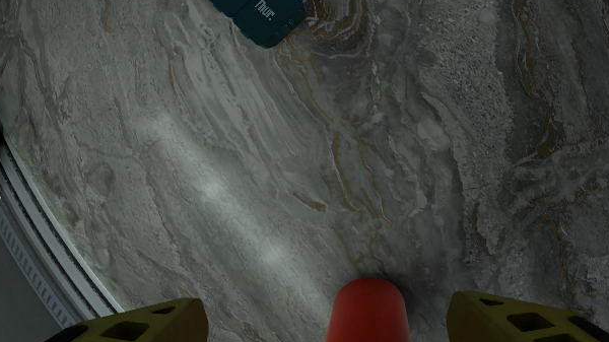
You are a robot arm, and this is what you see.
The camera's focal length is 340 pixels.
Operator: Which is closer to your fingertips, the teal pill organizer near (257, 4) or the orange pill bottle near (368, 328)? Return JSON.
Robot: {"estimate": "orange pill bottle"}
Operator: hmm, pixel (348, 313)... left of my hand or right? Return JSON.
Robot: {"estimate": "right"}
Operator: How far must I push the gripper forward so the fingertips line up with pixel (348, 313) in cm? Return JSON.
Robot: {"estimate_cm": 6.6}
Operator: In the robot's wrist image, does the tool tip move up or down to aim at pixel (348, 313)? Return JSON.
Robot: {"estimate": "down"}
